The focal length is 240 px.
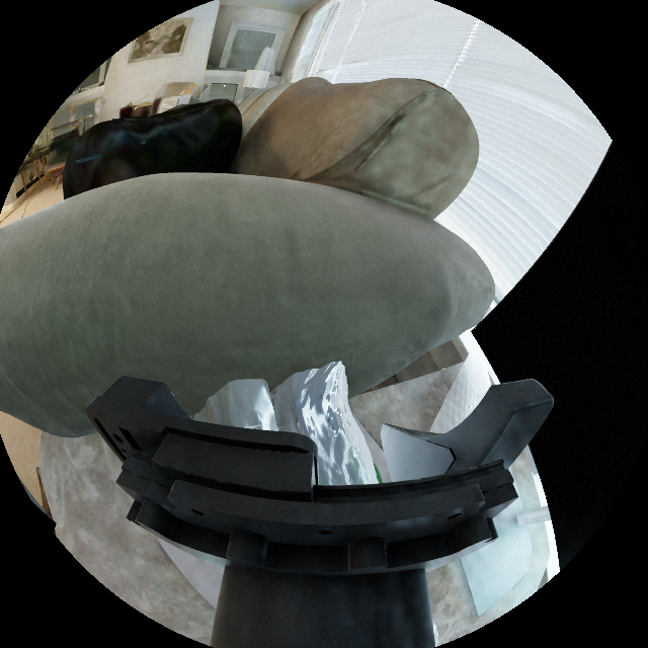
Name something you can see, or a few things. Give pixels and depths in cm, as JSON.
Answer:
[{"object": "sofa back cushion", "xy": [427, 156], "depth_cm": 19.7}]

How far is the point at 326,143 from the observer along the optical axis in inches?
8.32

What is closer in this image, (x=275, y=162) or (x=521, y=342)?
(x=521, y=342)

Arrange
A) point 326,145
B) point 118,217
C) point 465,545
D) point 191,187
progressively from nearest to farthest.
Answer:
point 465,545, point 118,217, point 191,187, point 326,145

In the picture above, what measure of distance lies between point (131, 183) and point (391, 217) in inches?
9.91

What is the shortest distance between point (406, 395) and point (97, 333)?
1.004ft

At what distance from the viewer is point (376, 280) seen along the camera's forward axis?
0.564 feet

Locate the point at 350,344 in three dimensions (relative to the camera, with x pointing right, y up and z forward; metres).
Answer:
(0.018, -0.014, 0.161)

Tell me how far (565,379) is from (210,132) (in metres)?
0.628

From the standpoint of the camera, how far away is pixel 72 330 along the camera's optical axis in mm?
84

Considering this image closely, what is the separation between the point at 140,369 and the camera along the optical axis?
10.7 centimetres

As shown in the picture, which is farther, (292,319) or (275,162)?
(275,162)

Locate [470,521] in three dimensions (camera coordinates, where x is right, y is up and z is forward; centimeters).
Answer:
(2.5, -3.5, 2.5)

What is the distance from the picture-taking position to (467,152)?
197 millimetres

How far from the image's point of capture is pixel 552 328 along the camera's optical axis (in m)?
0.131

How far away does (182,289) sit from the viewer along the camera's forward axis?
0.115 metres

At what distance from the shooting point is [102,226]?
98mm

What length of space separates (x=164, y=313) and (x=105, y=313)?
0.133ft
